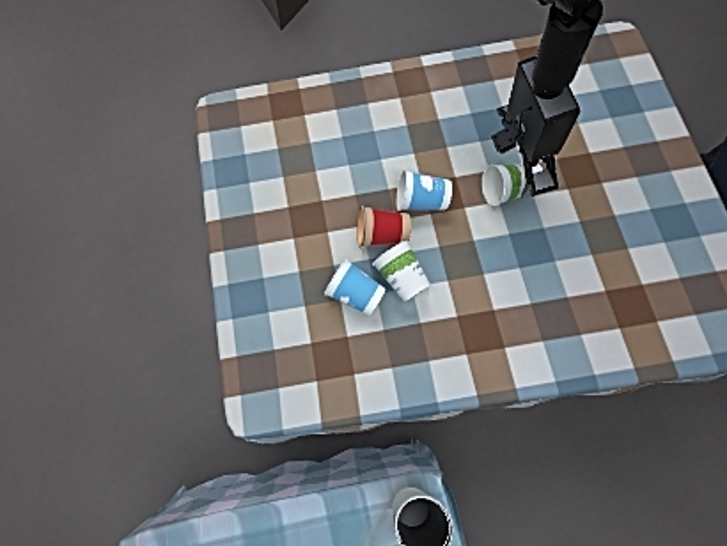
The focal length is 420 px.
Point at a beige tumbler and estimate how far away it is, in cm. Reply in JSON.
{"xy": [412, 520], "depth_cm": 69.1}
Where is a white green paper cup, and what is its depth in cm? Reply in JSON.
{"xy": [394, 265], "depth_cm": 67.0}
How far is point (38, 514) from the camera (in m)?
1.058
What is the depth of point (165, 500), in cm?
105.4
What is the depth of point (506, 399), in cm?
66.5
